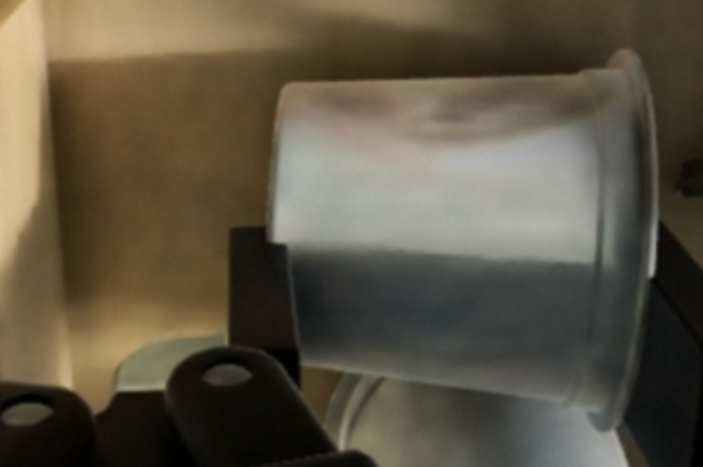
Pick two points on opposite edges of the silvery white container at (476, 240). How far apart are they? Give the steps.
True size ≈ 4.5 cm
Edge pixels: (266, 240), (655, 240)
Size in pixels = 655 - 266 = 389 px
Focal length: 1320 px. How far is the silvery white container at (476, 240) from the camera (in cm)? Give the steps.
Distance from the camera = focal length × true size / size in pixels = 1320 × 4.5 / 389 = 15.3 cm
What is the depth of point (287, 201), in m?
0.159
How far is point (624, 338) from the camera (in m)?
0.155
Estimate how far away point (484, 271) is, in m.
0.155
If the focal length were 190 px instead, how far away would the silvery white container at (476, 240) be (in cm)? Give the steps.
Distance from the camera = focal length × true size / size in pixels = 190 × 4.5 / 389 = 2.2 cm
